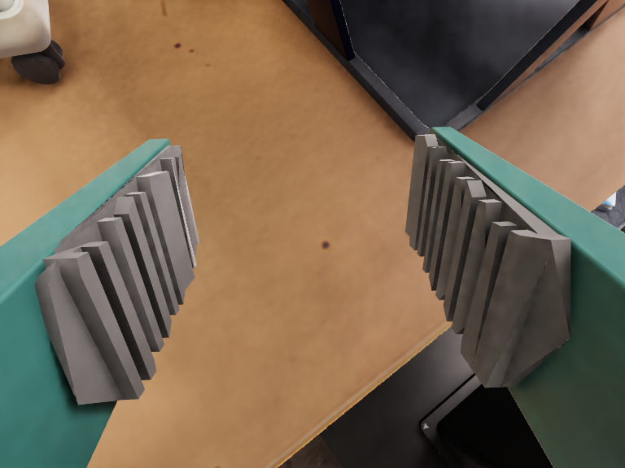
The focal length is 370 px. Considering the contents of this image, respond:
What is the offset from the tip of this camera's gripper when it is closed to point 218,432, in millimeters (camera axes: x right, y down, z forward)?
(-51, 122, 128)

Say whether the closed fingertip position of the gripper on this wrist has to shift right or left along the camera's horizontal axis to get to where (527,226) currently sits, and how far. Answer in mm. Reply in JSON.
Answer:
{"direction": "right", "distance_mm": 26}

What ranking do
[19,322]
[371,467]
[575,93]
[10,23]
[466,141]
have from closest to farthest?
[19,322] < [466,141] < [10,23] < [575,93] < [371,467]

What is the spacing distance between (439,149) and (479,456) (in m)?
0.552

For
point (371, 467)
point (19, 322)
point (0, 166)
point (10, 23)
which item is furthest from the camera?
point (371, 467)

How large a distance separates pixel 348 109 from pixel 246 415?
0.210 metres

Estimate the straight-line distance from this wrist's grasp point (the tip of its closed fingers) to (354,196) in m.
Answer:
0.170

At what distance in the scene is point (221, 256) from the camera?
23.4 centimetres

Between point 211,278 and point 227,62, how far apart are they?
159 millimetres

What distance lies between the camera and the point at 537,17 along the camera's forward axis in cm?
28.2

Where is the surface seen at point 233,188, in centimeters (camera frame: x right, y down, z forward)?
(-5.3, -3.0, 24.5)

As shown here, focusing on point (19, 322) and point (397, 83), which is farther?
point (397, 83)

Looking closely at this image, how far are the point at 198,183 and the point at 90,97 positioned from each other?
102mm

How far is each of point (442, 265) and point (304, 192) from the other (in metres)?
0.189

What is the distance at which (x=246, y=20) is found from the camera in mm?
280

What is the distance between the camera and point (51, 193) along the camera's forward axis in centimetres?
24.1

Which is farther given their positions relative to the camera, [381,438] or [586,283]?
[381,438]

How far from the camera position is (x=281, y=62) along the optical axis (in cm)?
27.2

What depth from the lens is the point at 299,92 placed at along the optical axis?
266mm

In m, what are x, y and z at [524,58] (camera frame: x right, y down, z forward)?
(0.133, -0.110, 0.231)

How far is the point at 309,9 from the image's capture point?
262mm

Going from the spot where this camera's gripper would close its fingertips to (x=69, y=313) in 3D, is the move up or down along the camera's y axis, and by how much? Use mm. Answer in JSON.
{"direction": "down", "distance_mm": 18}

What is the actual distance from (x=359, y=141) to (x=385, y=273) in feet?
0.307

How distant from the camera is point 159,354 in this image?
0.218 m

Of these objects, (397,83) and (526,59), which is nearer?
(526,59)

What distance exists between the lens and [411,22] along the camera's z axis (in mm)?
277

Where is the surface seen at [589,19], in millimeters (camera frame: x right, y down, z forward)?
(196, -152, 260)
